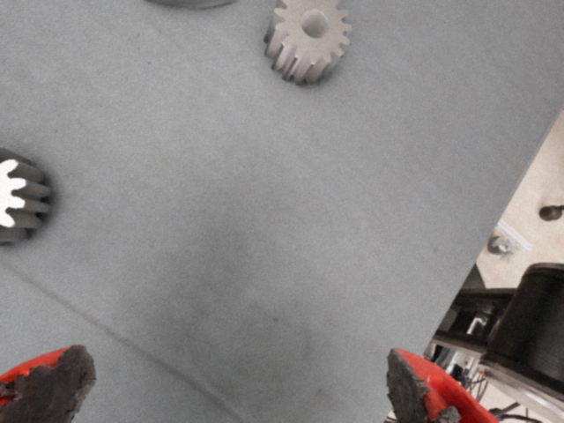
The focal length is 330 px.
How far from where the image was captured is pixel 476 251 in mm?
213

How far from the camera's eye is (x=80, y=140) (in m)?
0.157

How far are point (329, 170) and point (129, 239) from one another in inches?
4.43

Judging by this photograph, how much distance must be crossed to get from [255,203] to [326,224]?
0.140 feet

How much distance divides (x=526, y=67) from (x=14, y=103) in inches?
12.44

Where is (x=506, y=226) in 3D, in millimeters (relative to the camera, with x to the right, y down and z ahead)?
(821, 53, 1203)

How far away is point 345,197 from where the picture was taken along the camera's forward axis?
0.192m

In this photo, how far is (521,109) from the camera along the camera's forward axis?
23.3cm

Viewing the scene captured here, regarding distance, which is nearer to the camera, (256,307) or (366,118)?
(256,307)

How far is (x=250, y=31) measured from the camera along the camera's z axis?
0.603ft

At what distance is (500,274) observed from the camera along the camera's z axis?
1336 millimetres

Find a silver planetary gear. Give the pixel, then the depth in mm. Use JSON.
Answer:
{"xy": [304, 40], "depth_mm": 164}

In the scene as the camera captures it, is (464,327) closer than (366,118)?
No

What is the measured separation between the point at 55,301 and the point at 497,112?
28.5 centimetres

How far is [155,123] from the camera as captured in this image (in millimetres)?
167

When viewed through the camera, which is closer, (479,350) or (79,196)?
(79,196)

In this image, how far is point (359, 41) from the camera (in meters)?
0.202

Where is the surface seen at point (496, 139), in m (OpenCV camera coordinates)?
(0.147, -0.049, 0.225)
